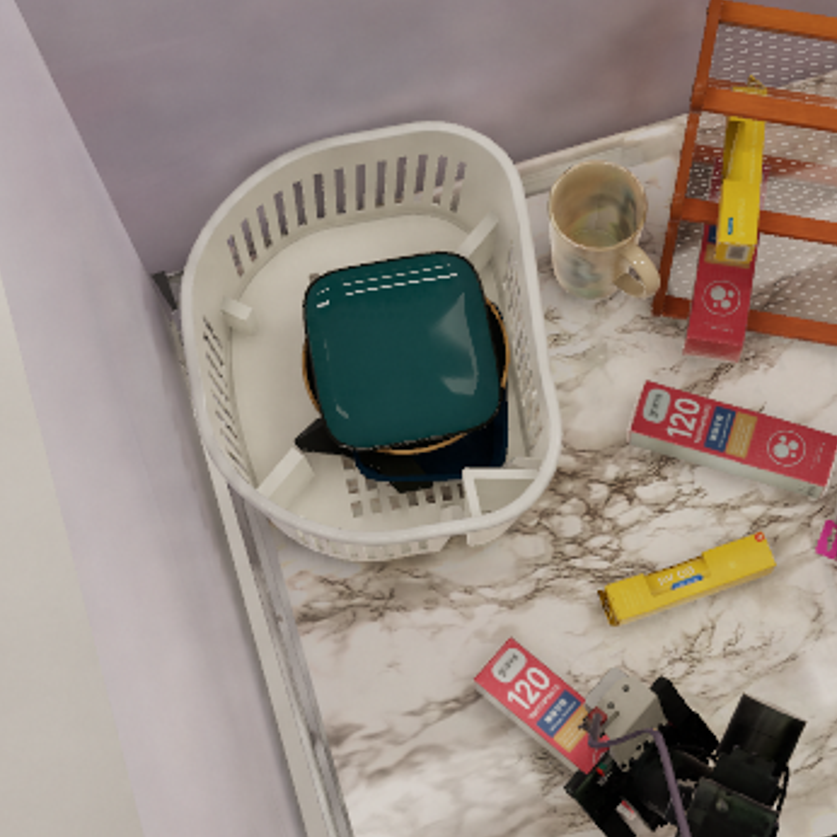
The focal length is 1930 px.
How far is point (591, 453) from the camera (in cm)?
190.1
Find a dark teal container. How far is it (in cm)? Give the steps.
Position in the image: (366, 364)
Edge pixels: (385, 259), (418, 442)
Size in the image = √((418 - 385)² + (442 - 259)²) = 186 px
True size ≈ 18.7 cm
Depth = focal length × true size / size in the image = 1930 × 18.7 / 186 = 194.0 cm
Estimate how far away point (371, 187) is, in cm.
190.1
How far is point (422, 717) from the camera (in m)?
1.844
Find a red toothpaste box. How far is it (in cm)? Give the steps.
Position in the image: (722, 429)
Edge pixels: (634, 411), (833, 469)
Size in the image = √((833 - 634)² + (469 - 411)²) = 207 px
True size ≈ 19.8 cm
Depth = focal length × true size / size in the image = 1930 × 19.8 / 207 = 184.6 cm
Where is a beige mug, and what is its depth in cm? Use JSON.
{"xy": [615, 206], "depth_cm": 189.0}
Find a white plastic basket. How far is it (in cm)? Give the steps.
Position in the image: (494, 497)
Edge pixels: (333, 138), (399, 555)
Size in the image = √((399 - 333)² + (555 - 138)²) = 422 px
True size ≈ 41.0 cm
Depth = focal length × true size / size in the image = 1930 × 41.0 / 422 = 187.5 cm
